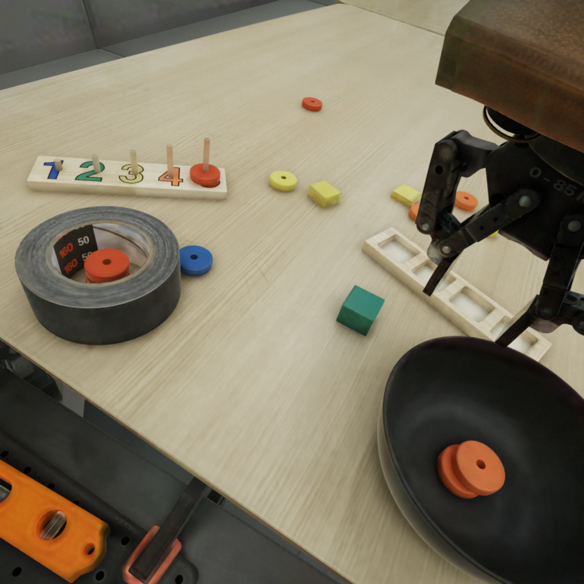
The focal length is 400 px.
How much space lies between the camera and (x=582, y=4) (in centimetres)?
11.4

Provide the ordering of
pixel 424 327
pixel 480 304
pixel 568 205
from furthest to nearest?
pixel 480 304
pixel 424 327
pixel 568 205

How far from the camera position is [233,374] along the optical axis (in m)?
0.339

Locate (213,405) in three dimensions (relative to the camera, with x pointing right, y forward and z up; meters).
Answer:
(-0.062, 0.318, -0.089)

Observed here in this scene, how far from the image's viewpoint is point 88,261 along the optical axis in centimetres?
35.4

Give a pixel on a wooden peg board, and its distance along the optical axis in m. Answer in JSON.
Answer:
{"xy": [166, 183], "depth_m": 0.483}

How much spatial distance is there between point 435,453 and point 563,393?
0.353 feet

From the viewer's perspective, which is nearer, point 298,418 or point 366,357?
point 298,418

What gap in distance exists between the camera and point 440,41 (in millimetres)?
1263

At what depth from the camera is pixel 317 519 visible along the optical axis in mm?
276

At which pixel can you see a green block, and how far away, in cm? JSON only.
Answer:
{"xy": [357, 305], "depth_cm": 38.4}

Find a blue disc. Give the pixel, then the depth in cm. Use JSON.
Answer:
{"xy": [193, 266], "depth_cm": 40.1}

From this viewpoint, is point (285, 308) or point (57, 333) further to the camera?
point (285, 308)

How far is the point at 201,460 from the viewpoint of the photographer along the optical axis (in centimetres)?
28.8

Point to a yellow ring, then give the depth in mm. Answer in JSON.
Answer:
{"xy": [289, 179], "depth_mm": 540}

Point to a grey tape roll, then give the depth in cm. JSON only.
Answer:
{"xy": [145, 292], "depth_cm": 32.1}

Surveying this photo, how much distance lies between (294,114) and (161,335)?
50.8 cm

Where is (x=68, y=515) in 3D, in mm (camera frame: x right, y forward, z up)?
(-166, 301, -166)

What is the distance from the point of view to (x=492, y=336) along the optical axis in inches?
15.88

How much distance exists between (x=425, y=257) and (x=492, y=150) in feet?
0.862

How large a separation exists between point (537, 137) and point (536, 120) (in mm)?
21

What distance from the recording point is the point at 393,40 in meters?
1.165

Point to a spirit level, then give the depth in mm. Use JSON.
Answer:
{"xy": [17, 513], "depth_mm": 296}
